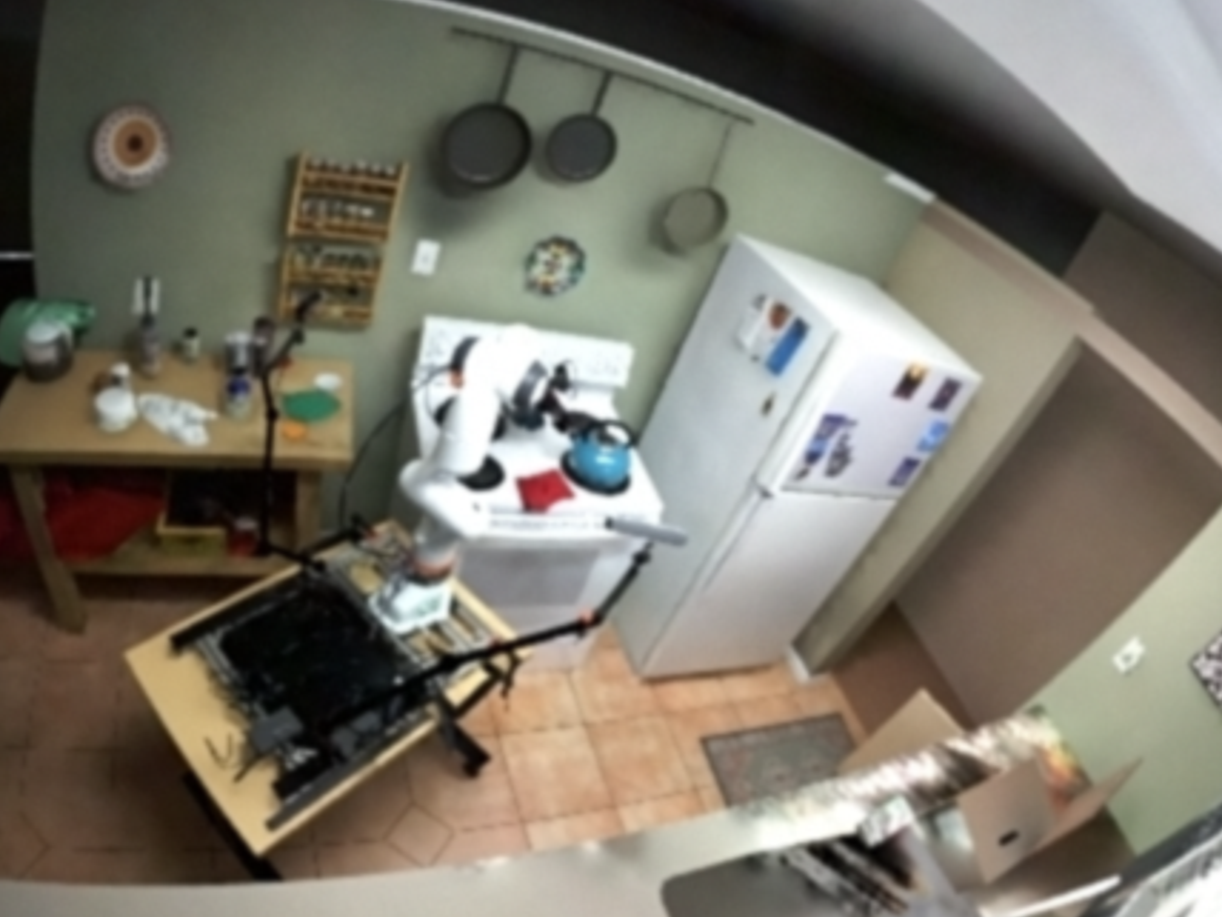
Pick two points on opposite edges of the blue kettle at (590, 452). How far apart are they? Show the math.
True size ≈ 17.8 cm
Endpoints: (571, 455), (627, 449)
Size in the image = √((627 - 571)² + (455 - 449)²) = 56 px
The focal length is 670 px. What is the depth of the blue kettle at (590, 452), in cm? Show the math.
Distance = focal length × true size / size in the image = 670 × 17.8 / 56 = 213.0 cm
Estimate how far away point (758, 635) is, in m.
2.787
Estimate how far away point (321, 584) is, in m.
1.562
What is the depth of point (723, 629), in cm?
264.3
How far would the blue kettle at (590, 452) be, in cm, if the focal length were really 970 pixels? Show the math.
Distance = focal length × true size / size in the image = 970 × 17.8 / 56 = 308.3 cm
